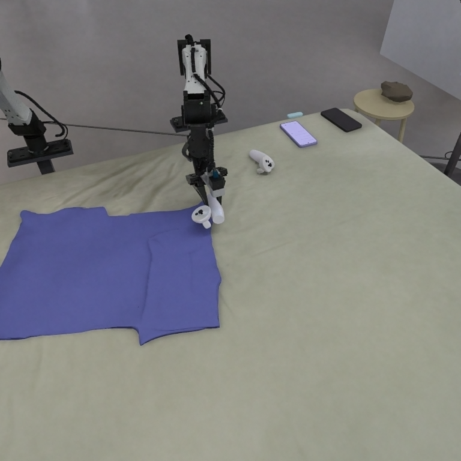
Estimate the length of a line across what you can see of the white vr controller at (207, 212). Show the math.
Physical span ≈ 6.8 cm
Opposite edges: (201, 206), (220, 223)
Apparent span = √((220 − 201)² + (223 − 206)²) = 25 px
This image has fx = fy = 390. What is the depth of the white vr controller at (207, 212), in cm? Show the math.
Depth = focal length × physical span ÷ apparent span = 390 × 6.8 ÷ 25 = 106.1 cm
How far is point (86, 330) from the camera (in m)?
0.856
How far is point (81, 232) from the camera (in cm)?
106.1
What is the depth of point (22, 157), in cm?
129.5
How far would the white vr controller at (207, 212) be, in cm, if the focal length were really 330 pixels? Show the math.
Depth = focal length × physical span ÷ apparent span = 330 × 6.8 ÷ 25 = 89.8 cm
